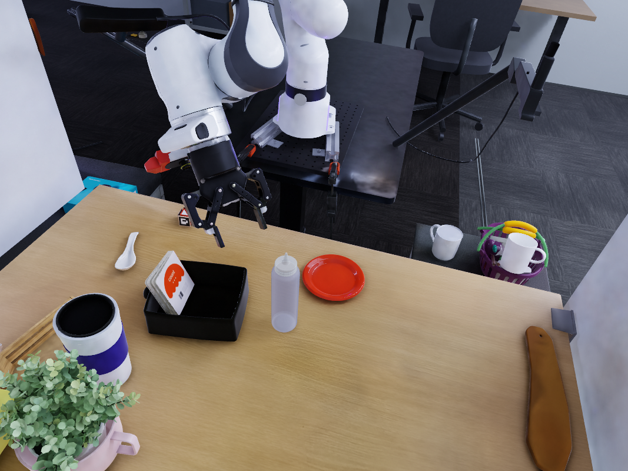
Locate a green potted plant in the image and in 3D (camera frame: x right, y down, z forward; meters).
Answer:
(52, 433), at (-0.322, 0.244, 0.561)

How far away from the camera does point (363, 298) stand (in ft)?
3.117

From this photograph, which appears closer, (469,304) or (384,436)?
(384,436)

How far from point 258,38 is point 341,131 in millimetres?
769

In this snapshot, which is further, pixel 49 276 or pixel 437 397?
pixel 49 276

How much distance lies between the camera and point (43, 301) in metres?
0.892

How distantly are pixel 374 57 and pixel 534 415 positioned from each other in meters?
1.610

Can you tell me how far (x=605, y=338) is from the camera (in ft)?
2.644

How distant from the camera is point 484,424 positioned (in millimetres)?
757

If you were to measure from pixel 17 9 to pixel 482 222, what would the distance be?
206.8 centimetres

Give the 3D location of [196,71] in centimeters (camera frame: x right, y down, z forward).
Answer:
(-17.9, -25.1, 68.9)

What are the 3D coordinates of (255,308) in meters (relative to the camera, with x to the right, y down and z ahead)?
(-0.118, 0.148, 0.913)

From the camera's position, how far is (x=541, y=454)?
2.338ft

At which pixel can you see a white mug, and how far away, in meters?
(448, 242), 1.193 meters

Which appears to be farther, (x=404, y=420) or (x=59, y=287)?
(x=59, y=287)

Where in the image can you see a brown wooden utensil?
[549, 445]

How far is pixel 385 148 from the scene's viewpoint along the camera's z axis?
137.3cm

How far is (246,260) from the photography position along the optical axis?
101.2 cm

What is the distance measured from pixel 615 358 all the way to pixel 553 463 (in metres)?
0.216

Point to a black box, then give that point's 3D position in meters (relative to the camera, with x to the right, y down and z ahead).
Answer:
(212,309), at (-0.202, 0.147, 0.899)

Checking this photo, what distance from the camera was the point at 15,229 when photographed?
103.7 centimetres

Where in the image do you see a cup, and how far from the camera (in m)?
(522, 253), 1.068 m

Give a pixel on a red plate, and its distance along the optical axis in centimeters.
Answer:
(341, 286), 96.8 centimeters
